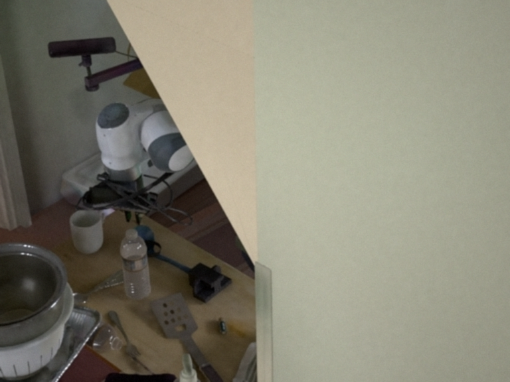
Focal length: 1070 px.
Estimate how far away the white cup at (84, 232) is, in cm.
279.6
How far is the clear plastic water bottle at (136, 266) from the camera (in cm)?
255.2
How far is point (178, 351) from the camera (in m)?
2.532
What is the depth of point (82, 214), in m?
2.827
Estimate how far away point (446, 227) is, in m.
1.108
